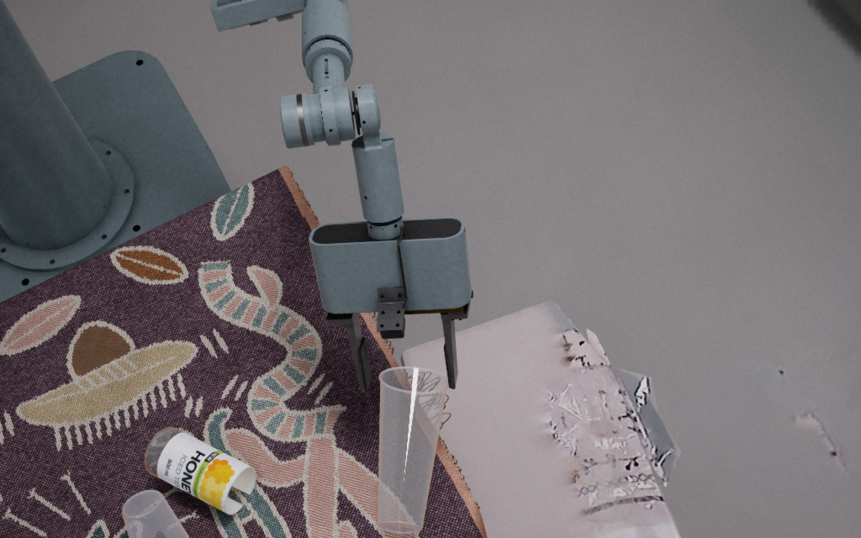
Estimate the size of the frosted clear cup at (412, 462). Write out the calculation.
True span ≈ 18.1 cm
Opposite edges: (412, 533), (413, 366)
Apparent span = √((413 − 412)² + (533 − 366)²) = 167 px
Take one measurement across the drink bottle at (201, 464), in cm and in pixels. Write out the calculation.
True span ≈ 5.8 cm
Opposite edges: (187, 493), (211, 446)
Apparent span = √((211 − 187)² + (493 − 446)²) = 53 px
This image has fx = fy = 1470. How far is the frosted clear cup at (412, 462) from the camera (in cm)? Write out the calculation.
Depth = focal length × true span / apparent span = 1470 × 18.1 / 167 = 159.3 cm
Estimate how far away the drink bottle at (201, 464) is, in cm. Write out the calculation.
Depth = focal length × true span / apparent span = 1470 × 5.8 / 53 = 160.9 cm
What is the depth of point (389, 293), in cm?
149.3
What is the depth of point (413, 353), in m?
2.04
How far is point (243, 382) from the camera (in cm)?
172.4
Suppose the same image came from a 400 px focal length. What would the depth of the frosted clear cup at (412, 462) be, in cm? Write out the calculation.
Depth = focal length × true span / apparent span = 400 × 18.1 / 167 = 43.4 cm
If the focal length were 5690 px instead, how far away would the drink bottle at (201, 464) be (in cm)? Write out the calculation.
Depth = focal length × true span / apparent span = 5690 × 5.8 / 53 = 622.7 cm
